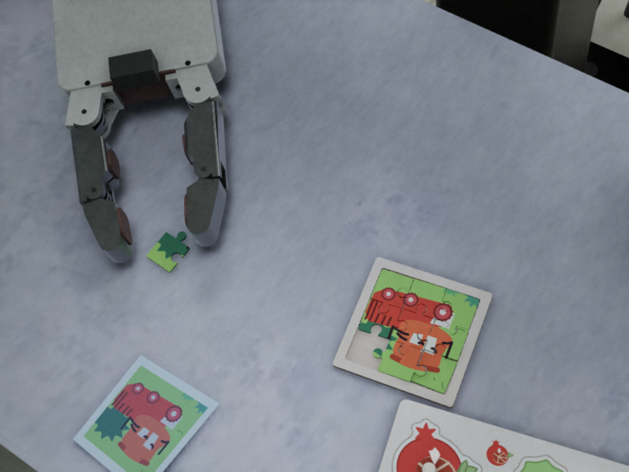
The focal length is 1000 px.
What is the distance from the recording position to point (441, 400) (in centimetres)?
83.0

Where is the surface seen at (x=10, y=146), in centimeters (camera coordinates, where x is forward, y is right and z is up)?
(100.0, -30.3, 8.9)

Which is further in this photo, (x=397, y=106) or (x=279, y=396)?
(x=397, y=106)

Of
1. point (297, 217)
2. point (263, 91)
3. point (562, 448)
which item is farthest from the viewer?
point (263, 91)

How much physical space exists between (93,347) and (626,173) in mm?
502

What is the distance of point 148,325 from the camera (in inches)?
35.33

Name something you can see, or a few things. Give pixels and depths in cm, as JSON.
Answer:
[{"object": "fruit peg puzzle board", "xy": [492, 450], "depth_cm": 80.5}, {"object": "picture card", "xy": [126, 440], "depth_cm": 85.2}, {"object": "wooden puzzle board", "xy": [349, 356], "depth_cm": 85.9}]

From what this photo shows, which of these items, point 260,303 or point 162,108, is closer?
point 260,303

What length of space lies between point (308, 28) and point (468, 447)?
453 millimetres

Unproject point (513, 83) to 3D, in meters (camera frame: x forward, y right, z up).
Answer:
(0.959, 0.190, 0.145)

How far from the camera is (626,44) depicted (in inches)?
72.09

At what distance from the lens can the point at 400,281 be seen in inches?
34.66

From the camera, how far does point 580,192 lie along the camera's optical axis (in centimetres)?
90.1

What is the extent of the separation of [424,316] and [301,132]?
224 millimetres

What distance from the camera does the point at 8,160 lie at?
0.993m

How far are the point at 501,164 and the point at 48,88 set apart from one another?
46.3cm

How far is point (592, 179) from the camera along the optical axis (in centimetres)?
90.5

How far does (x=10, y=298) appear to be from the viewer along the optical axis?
926 millimetres
